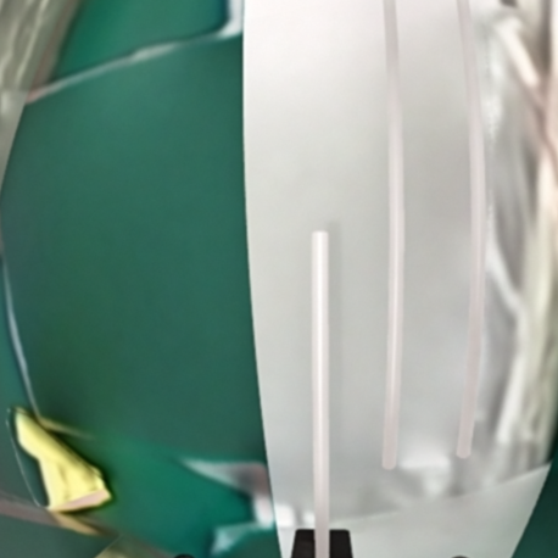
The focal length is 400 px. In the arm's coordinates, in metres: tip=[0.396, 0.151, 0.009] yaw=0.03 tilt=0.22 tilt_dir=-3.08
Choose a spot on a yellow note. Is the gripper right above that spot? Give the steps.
Yellow note: pixel (35, 448)
Going straight down, the gripper lands at: (331, 518)
Error right in the picture ≈ -0.166 m
Error up in the picture ≈ -0.002 m
Picture right, in the arm's axes = (cos(yaw), sin(yaw)) = (cos(0.03), sin(0.03)) = (1.000, 0.030)
Picture up, in the arm's axes = (-sin(yaw), cos(yaw)) = (-0.030, 1.000)
Move = error right × picture right + error up × picture up = -0.166 × (1.000, 0.030) + (-0.002) × (-0.030, 1.000) = (-0.166, -0.007) m
New position = tip + move = (0.396, 0.151) + (-0.166, -0.007) = (0.230, 0.144) m
Distance to move = √((-0.166)² + (-0.007)²) = 0.166 m
Lined up (within 0.02 m)? 0.166 ≥ 0.02, so no
